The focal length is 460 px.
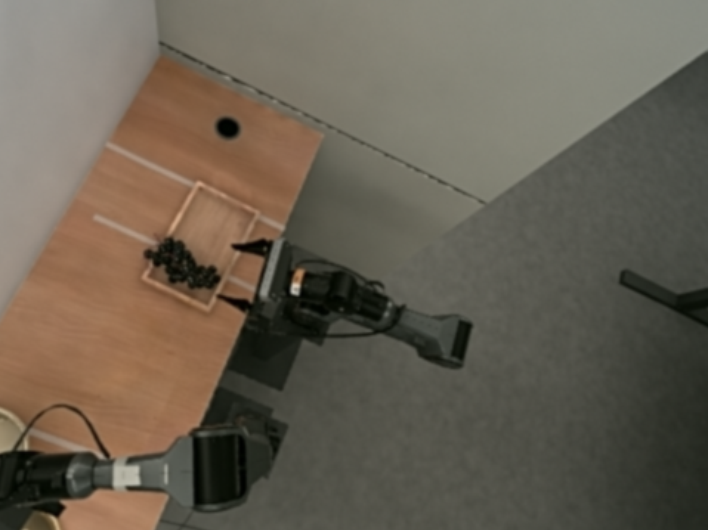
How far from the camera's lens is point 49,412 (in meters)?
0.808

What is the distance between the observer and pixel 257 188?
109.6cm

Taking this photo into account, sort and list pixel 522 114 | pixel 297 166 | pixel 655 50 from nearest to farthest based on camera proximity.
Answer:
1. pixel 655 50
2. pixel 522 114
3. pixel 297 166

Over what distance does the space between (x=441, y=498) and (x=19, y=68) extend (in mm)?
1831

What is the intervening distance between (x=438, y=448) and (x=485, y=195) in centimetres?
107.7

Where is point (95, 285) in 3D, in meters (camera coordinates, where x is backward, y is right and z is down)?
(-0.906, -0.549, 0.045)

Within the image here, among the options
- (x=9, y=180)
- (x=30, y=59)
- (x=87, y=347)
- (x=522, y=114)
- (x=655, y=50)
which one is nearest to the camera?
(x=30, y=59)

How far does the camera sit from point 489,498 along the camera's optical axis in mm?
1829

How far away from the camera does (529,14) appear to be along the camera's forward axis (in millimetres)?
793

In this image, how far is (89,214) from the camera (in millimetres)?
945

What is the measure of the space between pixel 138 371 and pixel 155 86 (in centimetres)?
68.1

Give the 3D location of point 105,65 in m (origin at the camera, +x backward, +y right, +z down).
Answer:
(-0.870, -0.490, -0.388)

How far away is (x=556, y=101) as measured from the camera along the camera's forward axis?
921 mm

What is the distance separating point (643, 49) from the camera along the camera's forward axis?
79.5 cm

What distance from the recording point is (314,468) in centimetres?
163.6

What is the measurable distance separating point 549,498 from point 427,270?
1.040 m

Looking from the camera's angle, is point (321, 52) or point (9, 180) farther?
point (321, 52)

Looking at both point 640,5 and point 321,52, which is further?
point 321,52

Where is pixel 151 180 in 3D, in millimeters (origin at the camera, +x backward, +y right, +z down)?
(-1014, -468, -190)

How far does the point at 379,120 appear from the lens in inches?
43.25

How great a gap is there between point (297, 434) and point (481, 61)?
1.329 metres

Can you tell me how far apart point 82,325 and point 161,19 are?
27.48 inches

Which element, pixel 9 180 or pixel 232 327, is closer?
pixel 9 180
